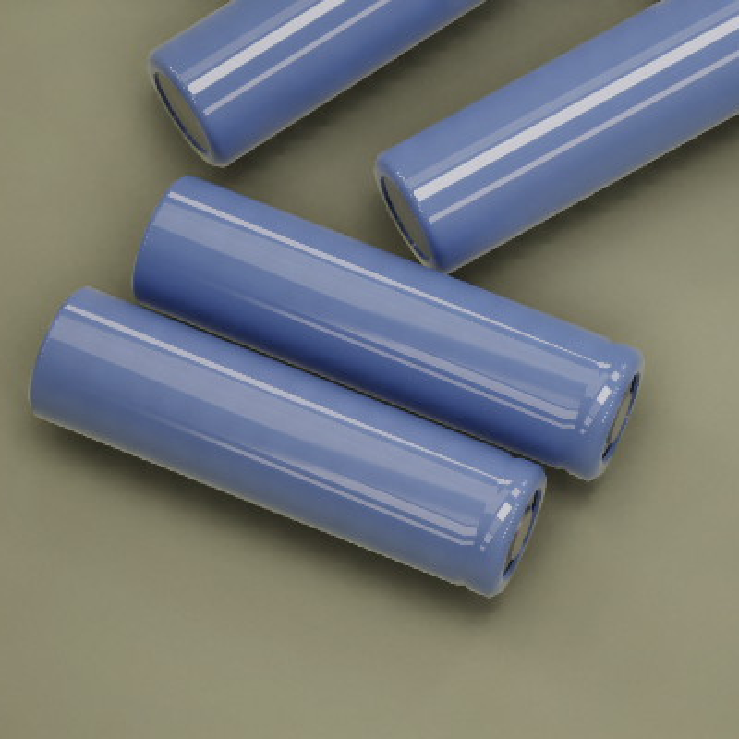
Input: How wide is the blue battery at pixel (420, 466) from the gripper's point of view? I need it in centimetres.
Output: 1.8
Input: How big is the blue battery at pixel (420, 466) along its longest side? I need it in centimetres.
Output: 6.7
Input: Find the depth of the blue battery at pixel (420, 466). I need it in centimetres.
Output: 55.7
